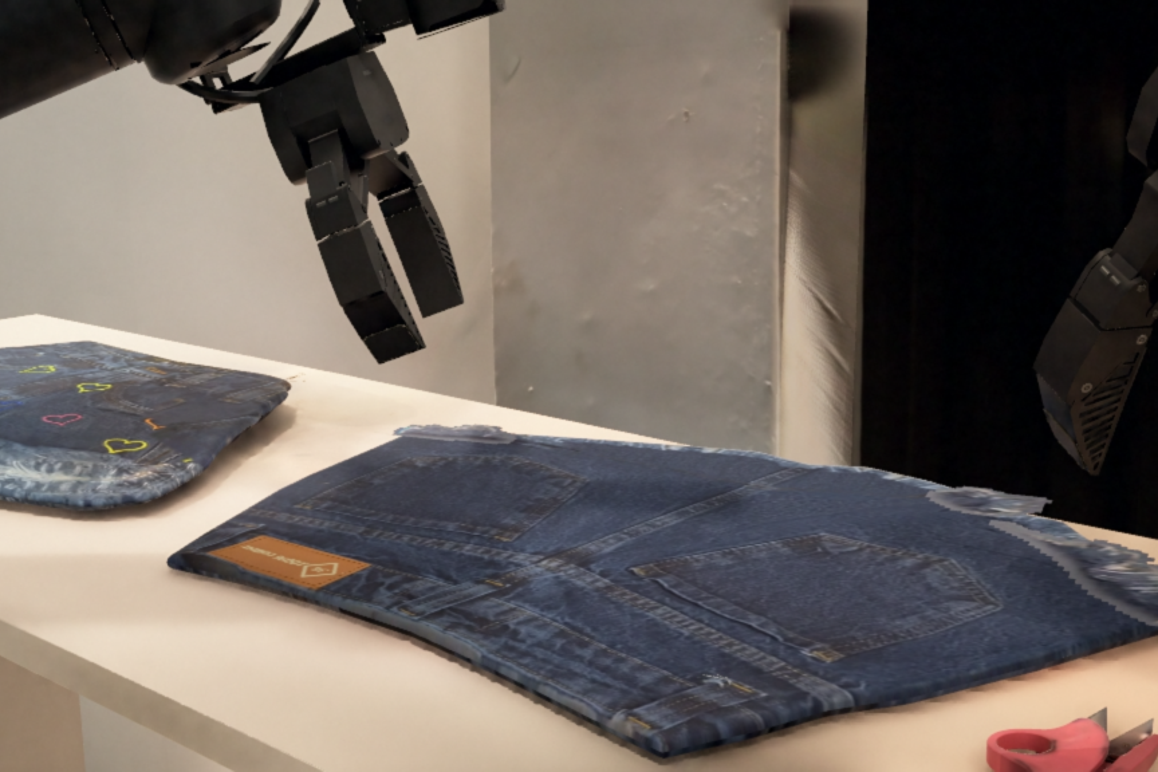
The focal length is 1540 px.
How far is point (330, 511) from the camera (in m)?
0.779
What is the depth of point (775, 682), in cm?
56.5
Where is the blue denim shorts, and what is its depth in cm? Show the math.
Pixel: (480, 551)
Edges: (174, 552), (1124, 644)
Span in the image = sqrt((1124 - 174)^2 + (644 - 552)^2) = 954 px
Physical span: about 41.3 cm
Distance = focal length * physical span / span in the image = 1540 * 41.3 / 954 = 66.7 cm
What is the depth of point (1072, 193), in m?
0.965
